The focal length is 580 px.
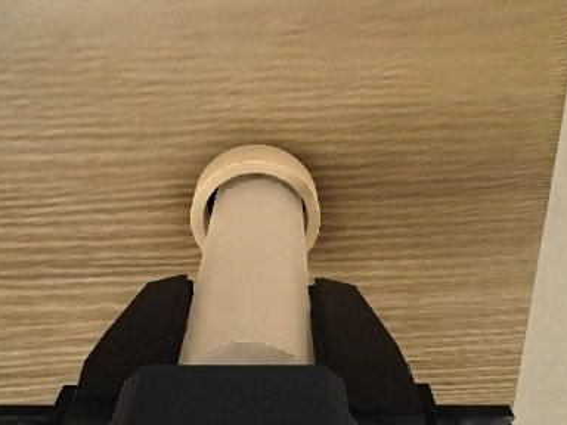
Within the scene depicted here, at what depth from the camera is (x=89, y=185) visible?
0.191 metres

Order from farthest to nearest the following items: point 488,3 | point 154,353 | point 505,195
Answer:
point 505,195, point 488,3, point 154,353

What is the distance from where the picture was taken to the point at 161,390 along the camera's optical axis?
0.071 meters

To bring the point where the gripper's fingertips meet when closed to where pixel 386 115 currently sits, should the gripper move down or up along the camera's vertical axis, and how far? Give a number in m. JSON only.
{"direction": "up", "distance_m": 0.056}

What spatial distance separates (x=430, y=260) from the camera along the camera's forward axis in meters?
0.208

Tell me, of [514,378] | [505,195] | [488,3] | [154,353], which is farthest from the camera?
[514,378]

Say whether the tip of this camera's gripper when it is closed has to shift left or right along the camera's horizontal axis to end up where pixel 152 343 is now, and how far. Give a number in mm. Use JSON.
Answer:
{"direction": "left", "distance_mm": 18}

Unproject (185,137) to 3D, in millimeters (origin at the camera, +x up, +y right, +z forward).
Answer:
(24, -31, 184)

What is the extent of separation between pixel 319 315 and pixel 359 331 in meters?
0.011

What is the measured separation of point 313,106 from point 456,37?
0.047 meters

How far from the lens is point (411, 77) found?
17.8 cm

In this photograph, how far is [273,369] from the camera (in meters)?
0.075

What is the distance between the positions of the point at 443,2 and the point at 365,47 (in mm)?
25

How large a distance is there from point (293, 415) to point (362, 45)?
13.0 cm

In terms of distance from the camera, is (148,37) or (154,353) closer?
(154,353)

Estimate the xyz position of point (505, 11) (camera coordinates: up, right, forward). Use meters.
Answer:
(0.059, 0.065, 0.170)

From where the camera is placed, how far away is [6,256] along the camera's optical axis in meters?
0.202

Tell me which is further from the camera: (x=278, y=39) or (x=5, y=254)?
(x=5, y=254)

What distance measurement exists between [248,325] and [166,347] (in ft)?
0.055

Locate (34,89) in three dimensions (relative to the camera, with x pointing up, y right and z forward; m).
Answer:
(0.038, -0.076, 0.176)

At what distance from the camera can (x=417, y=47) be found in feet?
0.570

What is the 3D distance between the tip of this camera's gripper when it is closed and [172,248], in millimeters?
64

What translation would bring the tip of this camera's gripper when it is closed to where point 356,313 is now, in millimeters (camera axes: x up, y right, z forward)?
(4, 24, -22)

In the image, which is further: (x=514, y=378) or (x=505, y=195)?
(x=514, y=378)

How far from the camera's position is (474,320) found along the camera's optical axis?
0.220 m

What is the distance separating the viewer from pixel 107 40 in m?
0.170

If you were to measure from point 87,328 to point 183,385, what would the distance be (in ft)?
0.520
